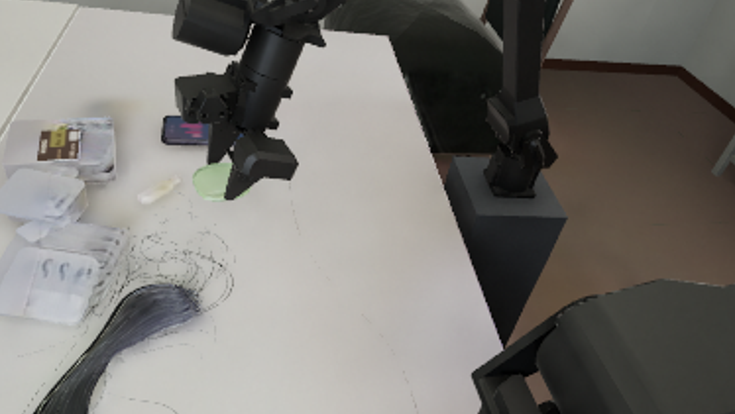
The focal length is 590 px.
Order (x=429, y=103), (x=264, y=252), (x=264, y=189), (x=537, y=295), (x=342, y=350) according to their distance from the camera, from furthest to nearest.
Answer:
(x=537, y=295) → (x=429, y=103) → (x=264, y=189) → (x=264, y=252) → (x=342, y=350)

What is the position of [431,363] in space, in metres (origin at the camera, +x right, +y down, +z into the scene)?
(0.066, 0.163, 0.616)

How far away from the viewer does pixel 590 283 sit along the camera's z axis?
1838 millimetres

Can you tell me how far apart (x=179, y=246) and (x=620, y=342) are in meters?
0.556

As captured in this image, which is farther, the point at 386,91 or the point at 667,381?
the point at 386,91

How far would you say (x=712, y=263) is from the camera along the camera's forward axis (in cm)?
200.9

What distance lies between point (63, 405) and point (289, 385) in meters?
0.194

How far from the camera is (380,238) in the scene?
0.751 metres

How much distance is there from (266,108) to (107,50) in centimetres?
52.0

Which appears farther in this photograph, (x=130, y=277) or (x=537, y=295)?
(x=537, y=295)

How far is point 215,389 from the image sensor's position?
0.557 m

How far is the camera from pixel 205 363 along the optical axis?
0.575 meters

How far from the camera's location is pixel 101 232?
65.8 centimetres

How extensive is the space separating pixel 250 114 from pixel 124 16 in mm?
633

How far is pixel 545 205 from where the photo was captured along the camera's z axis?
0.865 meters

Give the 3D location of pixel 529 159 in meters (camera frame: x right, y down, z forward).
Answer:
(0.221, -0.065, 0.801)

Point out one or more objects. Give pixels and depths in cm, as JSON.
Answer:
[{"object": "translucent plastic box", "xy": [105, 242], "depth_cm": 64.8}]

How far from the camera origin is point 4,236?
65.8 centimetres
